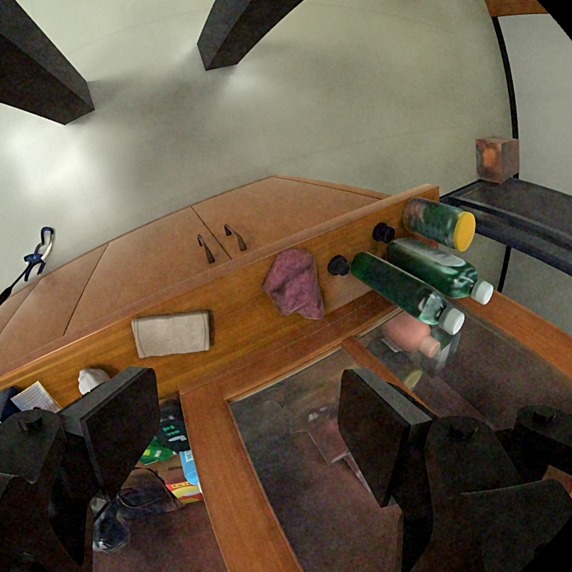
Of the dusky pink rag at 291,282 and the spot at pixel 540,258, the one farther from the camera is the spot at pixel 540,258.
The beige folded cloth at 172,336 lies at roughly 0.33 m from the camera.
The z-distance from the camera to the spot at pixel 143,563 is 0.30 m.
Along the camera's viewing axis, the spot at pixel 303,255 is 0.38 m out.
Along the camera's viewing axis, the spot at pixel 383,278 is 0.37 m out.
The actual distance between the beige folded cloth at 172,336 and the dusky pink rag at 291,282 is close to 0.18 m.
The spot at pixel 540,258 and the spot at pixel 383,278 are 1.47 m apart.
Given the spot at pixel 107,300 and the spot at pixel 447,259, the farther one from the lens is the spot at pixel 107,300.
